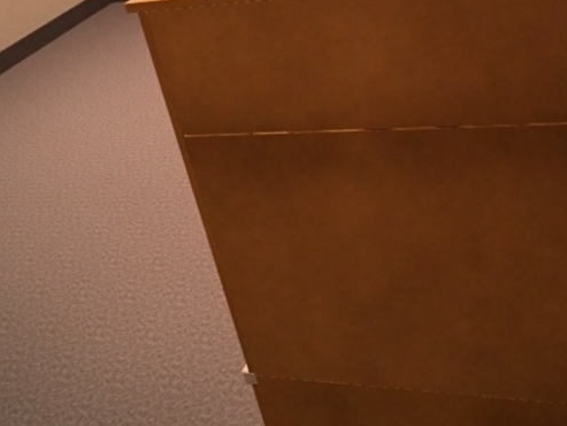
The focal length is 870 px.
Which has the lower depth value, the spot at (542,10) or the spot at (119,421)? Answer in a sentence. In the depth comparison of the spot at (542,10) and the spot at (119,421), the closer one is the spot at (542,10).
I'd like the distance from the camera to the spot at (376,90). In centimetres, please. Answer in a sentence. The camera is separated from the spot at (376,90) by 74.1 cm.
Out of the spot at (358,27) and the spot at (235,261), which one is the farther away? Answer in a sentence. Of the two, the spot at (358,27) and the spot at (235,261), the farther is the spot at (235,261).
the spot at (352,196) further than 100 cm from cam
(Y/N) N
